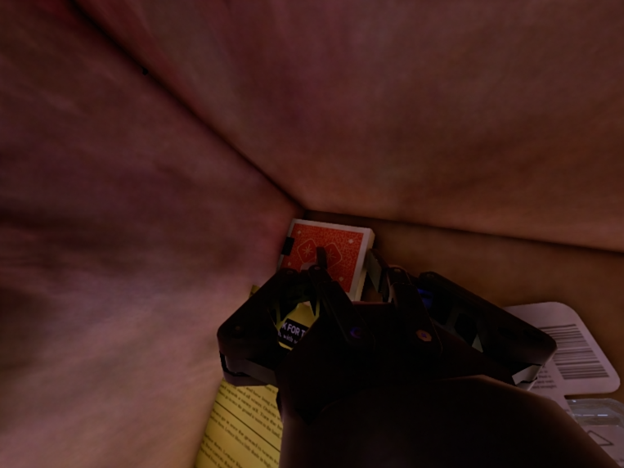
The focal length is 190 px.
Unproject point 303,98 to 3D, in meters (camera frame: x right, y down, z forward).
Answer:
(-0.004, -0.058, 0.080)

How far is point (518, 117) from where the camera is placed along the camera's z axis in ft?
0.212

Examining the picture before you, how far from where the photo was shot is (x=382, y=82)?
6.5 cm

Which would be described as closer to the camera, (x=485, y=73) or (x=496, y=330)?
(x=485, y=73)

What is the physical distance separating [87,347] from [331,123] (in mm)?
157

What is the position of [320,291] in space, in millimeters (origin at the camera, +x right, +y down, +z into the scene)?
(4, 30, 98)

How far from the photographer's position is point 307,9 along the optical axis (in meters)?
0.052

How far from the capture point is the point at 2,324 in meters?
0.068

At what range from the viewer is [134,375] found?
106mm

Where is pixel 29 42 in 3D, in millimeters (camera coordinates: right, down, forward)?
(-94, -64, 62)

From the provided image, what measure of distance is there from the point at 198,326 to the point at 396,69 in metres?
0.180

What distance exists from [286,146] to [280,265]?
4.94 inches

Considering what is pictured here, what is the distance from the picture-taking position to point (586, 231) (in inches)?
4.53

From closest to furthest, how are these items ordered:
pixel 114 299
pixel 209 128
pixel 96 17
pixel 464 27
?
pixel 464 27
pixel 96 17
pixel 114 299
pixel 209 128

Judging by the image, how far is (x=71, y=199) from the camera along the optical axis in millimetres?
76

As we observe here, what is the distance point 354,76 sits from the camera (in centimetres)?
6.6

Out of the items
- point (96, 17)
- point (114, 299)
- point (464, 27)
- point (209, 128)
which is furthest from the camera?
point (209, 128)

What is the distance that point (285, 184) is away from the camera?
0.178 m

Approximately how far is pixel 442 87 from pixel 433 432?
0.091 m

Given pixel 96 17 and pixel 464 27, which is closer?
pixel 464 27

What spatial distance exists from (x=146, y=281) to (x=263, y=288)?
0.218 ft

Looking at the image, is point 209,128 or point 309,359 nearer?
point 309,359

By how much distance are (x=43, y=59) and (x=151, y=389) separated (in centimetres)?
16.5
